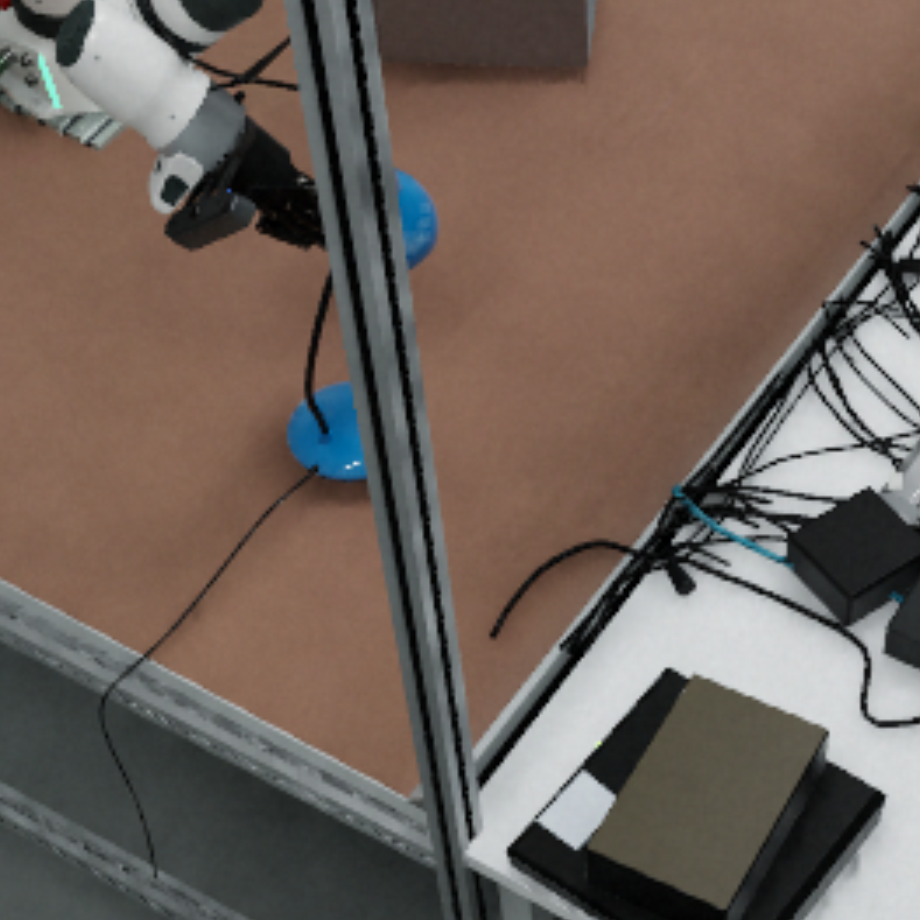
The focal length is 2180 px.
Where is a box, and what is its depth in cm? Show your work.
Pixel: (666, 827)
Opposite edges: (647, 910), (763, 703)
Apparent span = sqrt((763 - 647)^2 + (910 - 703)^2) = 237 px
Physical span ≈ 23.7 cm
Distance = focal length * physical span / apparent span = 2180 * 23.7 / 237 = 218.0 cm
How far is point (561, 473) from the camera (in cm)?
246.1
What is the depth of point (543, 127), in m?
2.79
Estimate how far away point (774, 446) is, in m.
2.49
